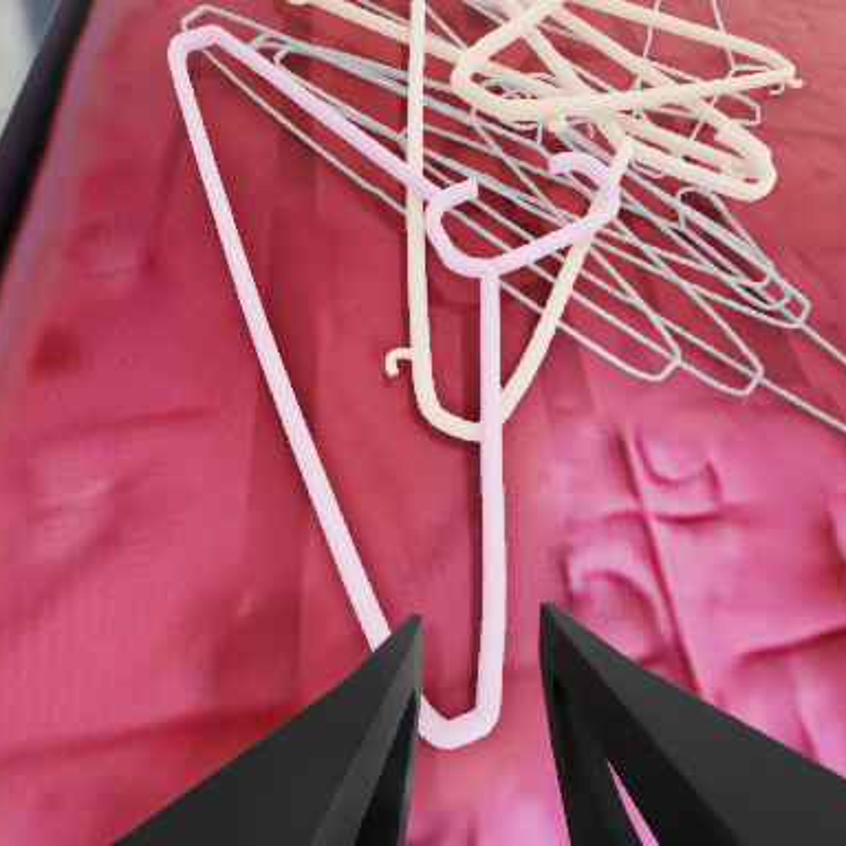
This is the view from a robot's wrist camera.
In the image from the wrist camera, what shift lines the gripper up on the pink plastic hanger seen at <289, 413>?
Options: right 8.0 cm, then down 3.5 cm | left 8.0 cm, then down 3.5 cm | left 8.0 cm, then up 3.5 cm | right 8.0 cm, then up 3.5 cm

left 8.0 cm, then up 3.5 cm

In the image from the wrist camera, what shift lines the gripper up on the peach hanger seen at <673, 93>?
Options: right 13.1 cm, then down 22.3 cm | left 13.1 cm, then up 22.3 cm | right 13.1 cm, then up 22.3 cm | left 13.1 cm, then down 22.3 cm

right 13.1 cm, then up 22.3 cm

In the image from the wrist camera, what shift lines the gripper up on pixel <719, 353>?
Options: right 14.3 cm, then up 5.8 cm | left 14.3 cm, then up 5.8 cm | left 14.3 cm, then down 5.8 cm | right 14.3 cm, then down 5.8 cm

right 14.3 cm, then up 5.8 cm

In the image from the wrist camera, what shift lines the gripper up on pixel <591, 100>?
Options: right 6.6 cm, then up 19.7 cm | left 6.6 cm, then up 19.7 cm | right 6.6 cm, then down 19.7 cm | left 6.6 cm, then down 19.7 cm

right 6.6 cm, then up 19.7 cm

In the image from the wrist camera, what shift lines the gripper up on pixel <558, 71>?
Options: left 5.7 cm, then up 23.8 cm | right 5.7 cm, then up 23.8 cm | left 5.7 cm, then down 23.8 cm | right 5.7 cm, then down 23.8 cm

right 5.7 cm, then up 23.8 cm

how far forward along the gripper's axis is the peach hanger seen at <673, 93> relative to the finger tips
Options: 22.0 cm | 13.4 cm

22.0 cm

How far is it, along the gripper's heading, from the fingertips to the pink plastic hanger seen at <289, 413>?
Options: 9.1 cm | 6.1 cm | 4.1 cm

9.1 cm

how far do the fingers have to go forward to get to pixel <558, 71>
Options: 11.9 cm | 22.6 cm

22.6 cm

